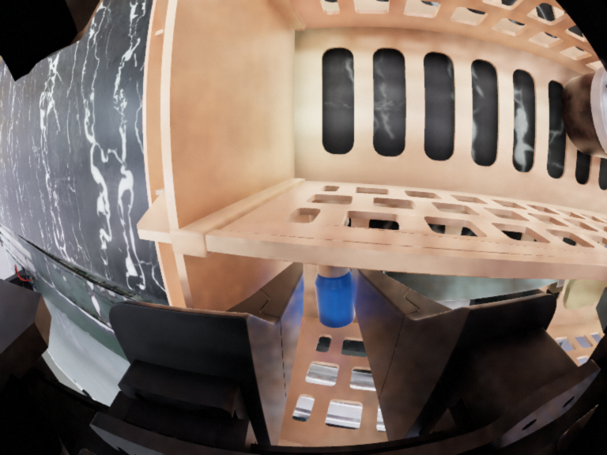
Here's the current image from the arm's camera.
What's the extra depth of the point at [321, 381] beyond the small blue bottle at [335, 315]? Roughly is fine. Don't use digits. six centimetres
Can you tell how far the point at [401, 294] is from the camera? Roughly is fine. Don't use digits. seven centimetres
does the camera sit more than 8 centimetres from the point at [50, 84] yep
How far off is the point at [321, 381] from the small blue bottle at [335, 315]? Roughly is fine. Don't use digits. ten centimetres
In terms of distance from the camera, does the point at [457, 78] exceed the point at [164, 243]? nope
